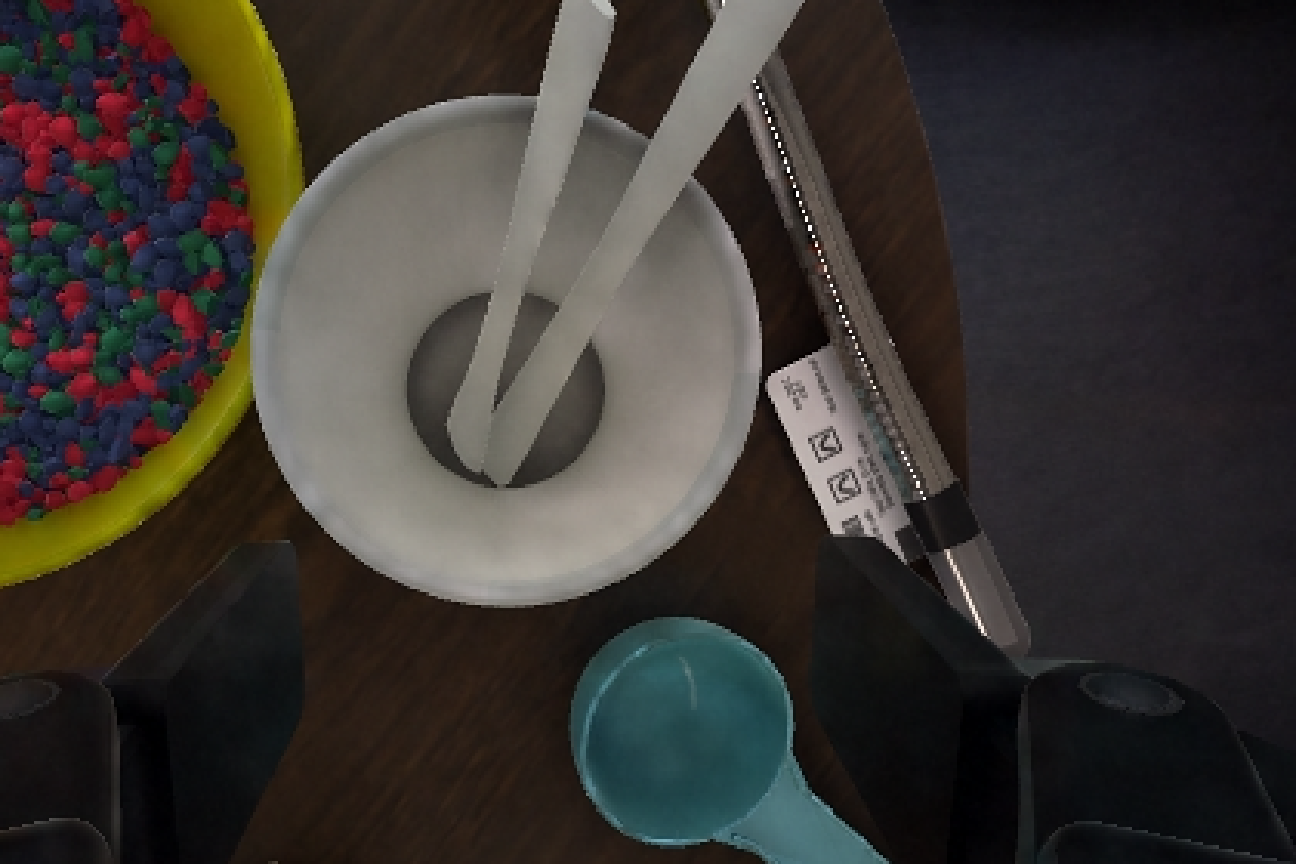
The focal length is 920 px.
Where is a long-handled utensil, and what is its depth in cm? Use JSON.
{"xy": [862, 427], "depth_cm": 26.8}
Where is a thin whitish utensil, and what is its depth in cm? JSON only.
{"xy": [594, 29], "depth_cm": 13.0}
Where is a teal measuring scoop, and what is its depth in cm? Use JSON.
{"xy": [652, 732], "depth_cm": 27.2}
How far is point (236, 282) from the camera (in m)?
0.24
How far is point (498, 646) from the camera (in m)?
0.27
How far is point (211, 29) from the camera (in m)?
0.22
